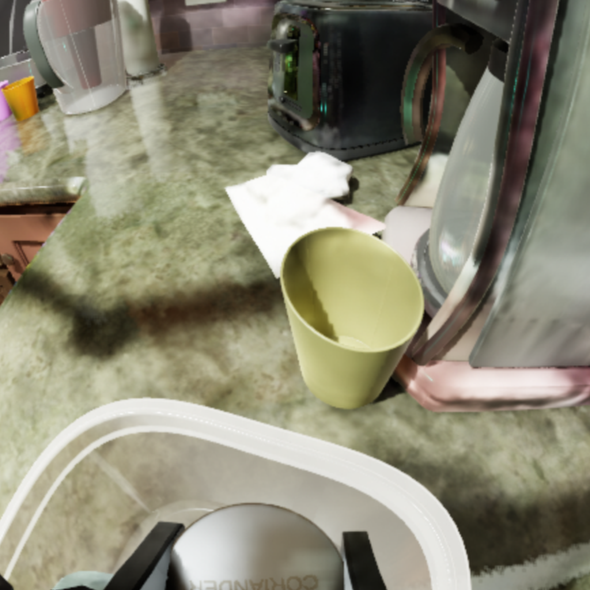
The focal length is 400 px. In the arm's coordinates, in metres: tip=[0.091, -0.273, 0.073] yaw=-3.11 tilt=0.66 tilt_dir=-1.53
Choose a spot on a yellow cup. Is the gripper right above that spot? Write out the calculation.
Yellow cup: at (366, 317)
Where the gripper would land: (276, 571)
Offset right in the image: about 0.054 m
Offset up in the image: about 0.162 m
Image right, in the arm's axes = (cos(yaw), sin(yaw)) = (cos(-3.11), sin(-3.11)) = (-1.000, -0.032)
Image up, in the arm's axes = (-sin(yaw), cos(yaw)) = (0.032, -1.000)
Move = offset right * image right + offset up * image up = 0.054 * (-1.000, -0.032) + 0.162 * (0.032, -1.000) = (-0.049, -0.164) m
Goal = tip + move = (0.091, -0.273) + (-0.049, -0.164) = (0.042, -0.437) m
Length of the move = sqrt((-0.049)^2 + (-0.164)^2) = 0.171 m
Lined up (within 0.02 m)? 0.171 >= 0.02, so no
